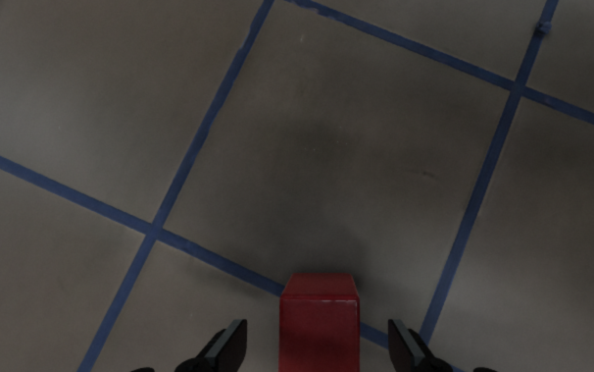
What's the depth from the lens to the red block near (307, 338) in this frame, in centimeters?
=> 13.5 centimeters
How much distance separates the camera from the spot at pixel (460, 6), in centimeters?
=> 18.7 centimeters
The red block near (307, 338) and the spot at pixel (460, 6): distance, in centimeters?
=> 29.7 centimeters
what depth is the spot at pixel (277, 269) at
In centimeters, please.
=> 19.1 centimeters
